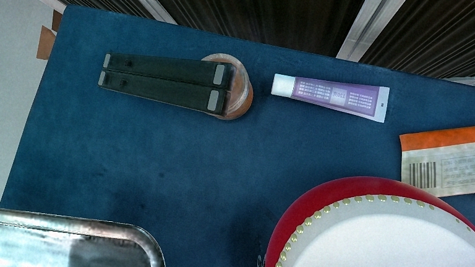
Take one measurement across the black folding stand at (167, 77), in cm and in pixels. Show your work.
Physical size: about 6.3 cm
Edge pixels: (161, 102), (172, 57)
Size in pixels = sqrt((172 - 161)^2 + (102 - 57)^2) = 46 px
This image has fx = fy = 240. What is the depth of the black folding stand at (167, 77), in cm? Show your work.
Depth = focal length * physical size / size in pixels = 240 * 6.3 / 46 = 32.9 cm
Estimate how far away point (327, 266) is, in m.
0.218
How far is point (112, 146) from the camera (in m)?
0.413
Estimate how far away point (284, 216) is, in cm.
27.8
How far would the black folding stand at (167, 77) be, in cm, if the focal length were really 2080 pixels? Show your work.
Depth = focal length * physical size / size in pixels = 2080 * 6.3 / 46 = 284.9 cm
